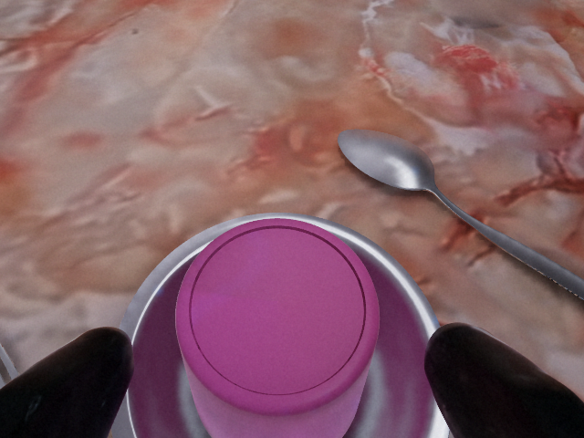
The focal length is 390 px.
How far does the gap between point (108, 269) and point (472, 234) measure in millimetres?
206

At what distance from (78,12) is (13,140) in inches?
6.25

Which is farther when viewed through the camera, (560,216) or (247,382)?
(560,216)

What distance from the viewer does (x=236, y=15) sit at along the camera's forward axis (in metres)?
0.349

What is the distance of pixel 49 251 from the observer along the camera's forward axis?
21.2 centimetres

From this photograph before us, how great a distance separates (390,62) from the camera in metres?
0.319

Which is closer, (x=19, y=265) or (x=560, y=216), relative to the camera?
(x=19, y=265)

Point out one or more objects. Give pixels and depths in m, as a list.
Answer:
- magenta cup (304, 315): 0.103 m
- silver spoon (375, 154): 0.246 m

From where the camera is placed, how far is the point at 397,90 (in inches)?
11.80

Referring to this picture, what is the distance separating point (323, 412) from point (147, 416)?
0.077 m

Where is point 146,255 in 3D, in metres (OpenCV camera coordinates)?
(-0.081, 0.020, 0.214)

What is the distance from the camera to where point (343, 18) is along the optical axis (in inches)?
13.85

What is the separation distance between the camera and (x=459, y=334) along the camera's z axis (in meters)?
0.091

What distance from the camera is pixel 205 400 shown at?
4.13 inches

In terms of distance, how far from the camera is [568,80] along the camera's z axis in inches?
12.42

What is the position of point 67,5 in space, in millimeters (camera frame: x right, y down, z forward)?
(-204, -194, 348)

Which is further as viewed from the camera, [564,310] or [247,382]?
[564,310]

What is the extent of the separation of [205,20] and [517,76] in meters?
0.263
